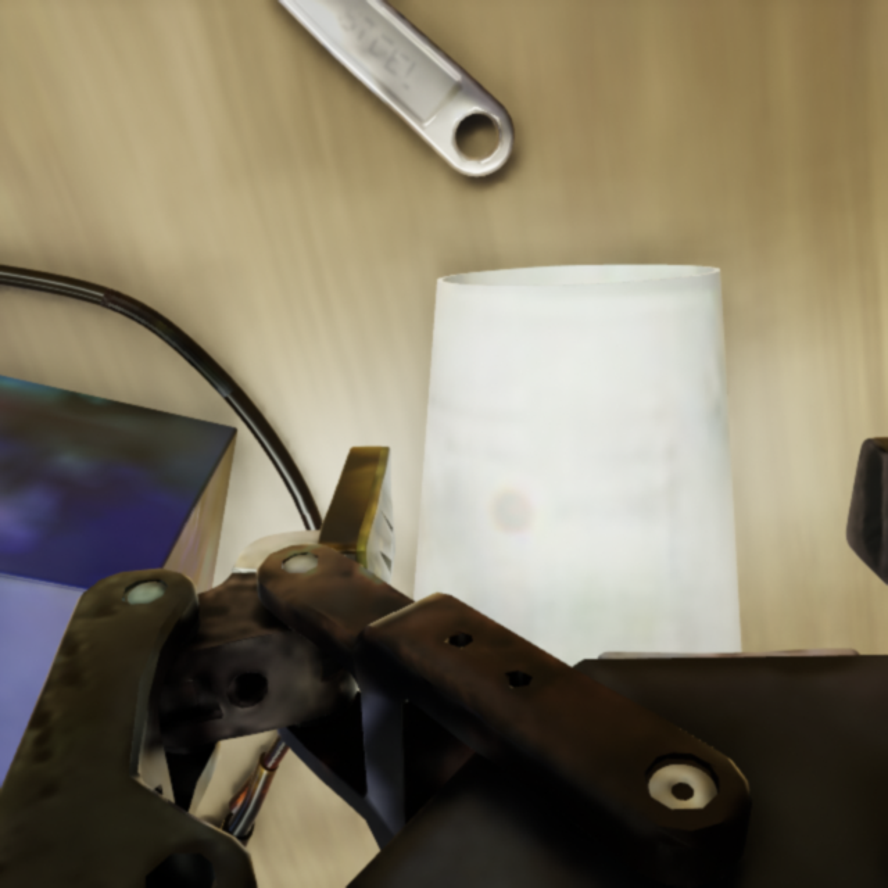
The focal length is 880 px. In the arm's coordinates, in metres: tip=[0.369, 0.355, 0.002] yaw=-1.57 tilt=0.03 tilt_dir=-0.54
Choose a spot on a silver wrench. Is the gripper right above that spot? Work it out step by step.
Silver wrench: at (436, 88)
Where the gripper would land: (566, 366)
Error right in the image ≈ -0.032 m
Error up in the image ≈ 0.066 m
Image right, in the arm's axes = (cos(yaw), sin(yaw)) = (cos(-1.57), sin(-1.57)) = (0.001, -1.000)
Image up, in the arm's axes = (-sin(yaw), cos(yaw)) = (1.000, 0.001)
Move = error right × image right + error up × image up = -0.032 × (0.001, -1.000) + 0.066 × (1.000, 0.001) = (0.066, 0.032) m
New position = tip + move = (0.369, 0.355) + (0.066, 0.032) = (0.435, 0.387) m
Length of the move = √(0.066² + 0.032²) = 0.073 m
Lined up (within 0.02 m)? 0.073 ≥ 0.02, so no
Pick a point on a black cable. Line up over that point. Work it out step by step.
Black cable: at (25, 276)
Where the gripper would land: (566, 366)
Error right in the image ≈ -0.130 m
Error up in the image ≈ 0.027 m
Image right, in the arm's axes = (cos(yaw), sin(yaw)) = (cos(-1.57), sin(-1.57)) = (0.001, -1.000)
Image up, in the arm's axes = (-sin(yaw), cos(yaw)) = (1.000, 0.001)
Move = error right × image right + error up × image up = -0.130 × (0.001, -1.000) + 0.027 × (1.000, 0.001) = (0.027, 0.130) m
New position = tip + move = (0.369, 0.355) + (0.027, 0.130) = (0.396, 0.485) m
Length of the move = √(0.027² + 0.130²) = 0.133 m
Lined up already (within 0.02 m)? 0.133 ≥ 0.02, so no
